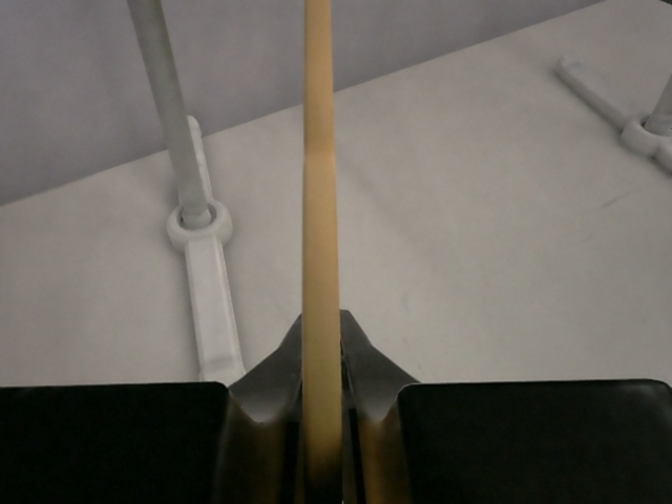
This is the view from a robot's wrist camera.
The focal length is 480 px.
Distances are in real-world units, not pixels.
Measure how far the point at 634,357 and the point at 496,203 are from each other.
0.195 m
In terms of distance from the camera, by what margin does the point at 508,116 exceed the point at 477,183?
0.083 m
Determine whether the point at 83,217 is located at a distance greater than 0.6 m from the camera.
No
